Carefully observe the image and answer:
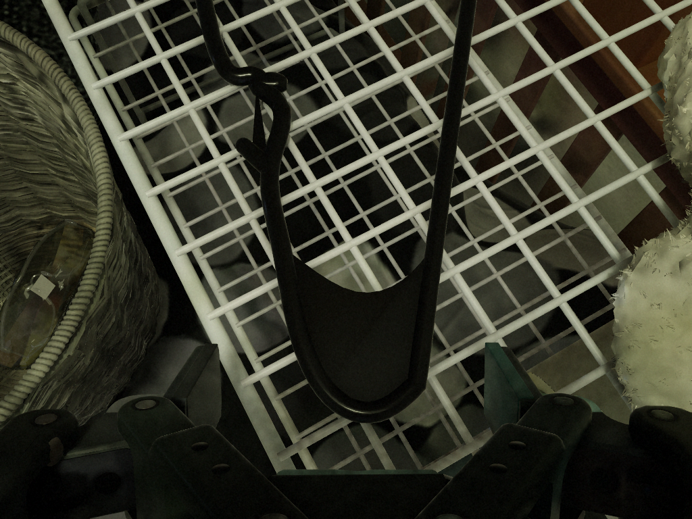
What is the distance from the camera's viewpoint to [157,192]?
9.68 inches

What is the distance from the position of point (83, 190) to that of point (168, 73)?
0.993 feet

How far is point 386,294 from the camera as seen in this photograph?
0.742ft

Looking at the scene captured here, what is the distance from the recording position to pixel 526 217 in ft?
2.24

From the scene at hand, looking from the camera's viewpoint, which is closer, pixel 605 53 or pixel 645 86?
pixel 645 86

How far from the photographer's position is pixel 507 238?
0.24m

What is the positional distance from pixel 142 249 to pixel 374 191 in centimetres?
21.5

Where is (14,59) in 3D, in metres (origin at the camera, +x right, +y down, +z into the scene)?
(-0.182, -0.110, 0.364)

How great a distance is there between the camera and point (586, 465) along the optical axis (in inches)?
5.40

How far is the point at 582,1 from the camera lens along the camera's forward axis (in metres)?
0.57

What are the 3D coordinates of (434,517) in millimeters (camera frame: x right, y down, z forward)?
(13, 38, 97)

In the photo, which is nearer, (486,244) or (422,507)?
(422,507)

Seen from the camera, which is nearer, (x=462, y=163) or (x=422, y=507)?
(x=422, y=507)

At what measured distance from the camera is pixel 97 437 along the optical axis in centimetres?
13.9

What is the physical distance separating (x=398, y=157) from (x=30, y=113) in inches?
9.67

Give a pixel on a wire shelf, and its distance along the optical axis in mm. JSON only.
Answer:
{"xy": [553, 303], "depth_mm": 230}

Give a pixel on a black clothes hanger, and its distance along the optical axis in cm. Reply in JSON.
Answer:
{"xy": [336, 344], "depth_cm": 22.0}

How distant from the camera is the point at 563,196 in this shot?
741mm

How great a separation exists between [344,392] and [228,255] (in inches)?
16.00
